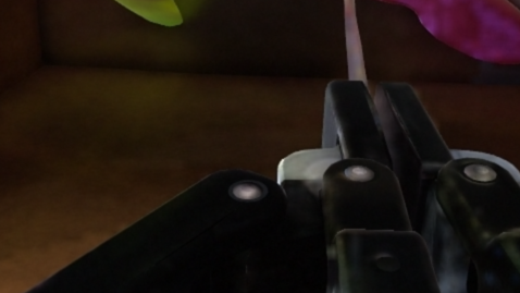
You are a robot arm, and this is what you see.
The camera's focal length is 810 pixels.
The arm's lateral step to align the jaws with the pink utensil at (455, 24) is 0.062 meters right.
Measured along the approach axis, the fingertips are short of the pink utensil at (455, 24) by 0.144 meters.
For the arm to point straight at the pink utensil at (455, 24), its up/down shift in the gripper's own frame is 0.028 meters down.
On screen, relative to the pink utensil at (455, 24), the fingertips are lower.
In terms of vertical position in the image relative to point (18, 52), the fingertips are further down.
